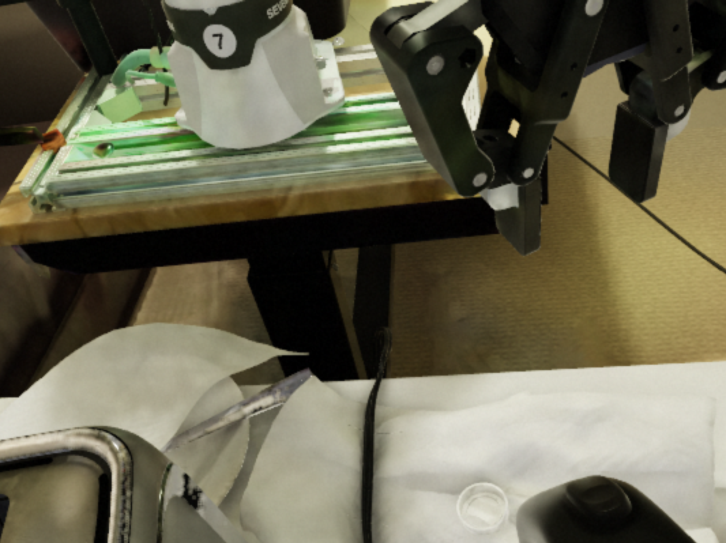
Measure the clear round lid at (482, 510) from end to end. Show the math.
Actual size ≈ 3.1 cm
Edges: (482, 483), (482, 534)
Apparent size = 534 - 483 = 51 px
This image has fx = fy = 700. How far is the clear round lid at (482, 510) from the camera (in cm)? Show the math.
Depth = focal length · actual size / apparent size = 700 · 3.1 / 51 = 42.5 cm
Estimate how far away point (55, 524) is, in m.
0.262
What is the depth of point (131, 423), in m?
0.497
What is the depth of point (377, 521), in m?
0.435
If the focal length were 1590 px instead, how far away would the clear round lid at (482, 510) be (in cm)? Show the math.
Depth = focal length · actual size / apparent size = 1590 · 3.1 / 51 = 96.6 cm
